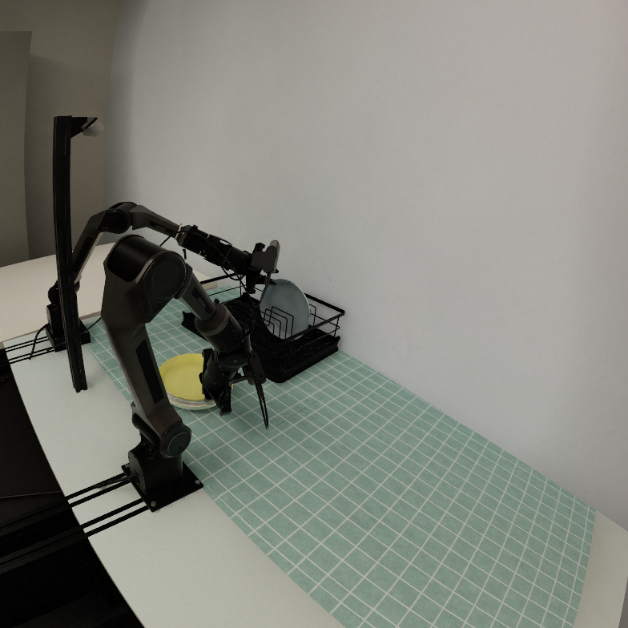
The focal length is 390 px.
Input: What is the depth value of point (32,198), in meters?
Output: 1.896 m
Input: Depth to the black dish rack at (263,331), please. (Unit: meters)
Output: 0.971 m
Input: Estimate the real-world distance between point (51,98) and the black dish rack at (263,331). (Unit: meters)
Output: 2.099 m
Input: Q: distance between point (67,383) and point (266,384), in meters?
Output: 0.508 m
